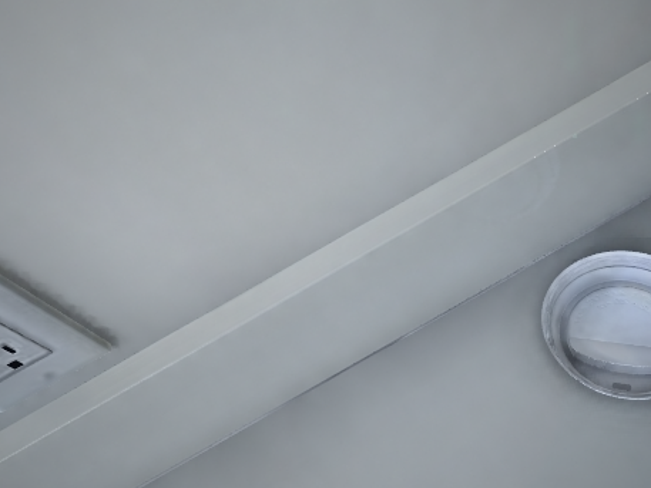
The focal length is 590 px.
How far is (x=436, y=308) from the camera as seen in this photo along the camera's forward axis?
38.9 cm

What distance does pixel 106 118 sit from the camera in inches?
9.08

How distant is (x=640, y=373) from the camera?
0.332 meters

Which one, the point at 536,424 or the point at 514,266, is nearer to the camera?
the point at 536,424

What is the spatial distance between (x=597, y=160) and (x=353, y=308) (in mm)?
168

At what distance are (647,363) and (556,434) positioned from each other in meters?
0.066

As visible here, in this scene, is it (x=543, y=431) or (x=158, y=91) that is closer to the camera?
(x=158, y=91)

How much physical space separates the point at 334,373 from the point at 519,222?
0.519 feet

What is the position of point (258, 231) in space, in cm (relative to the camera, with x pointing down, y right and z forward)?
(-0.7, -3.4, 30.5)

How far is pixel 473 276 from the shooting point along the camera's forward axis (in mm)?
378

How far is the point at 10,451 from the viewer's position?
331 millimetres

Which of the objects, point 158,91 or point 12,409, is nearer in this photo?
point 158,91

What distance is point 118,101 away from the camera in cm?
22.7

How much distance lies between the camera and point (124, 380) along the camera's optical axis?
1.082 feet

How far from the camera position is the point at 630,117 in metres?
0.320

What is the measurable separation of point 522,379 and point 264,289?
0.167 meters

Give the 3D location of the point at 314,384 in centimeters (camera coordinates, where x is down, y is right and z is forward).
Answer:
(9.6, -0.7, 40.0)
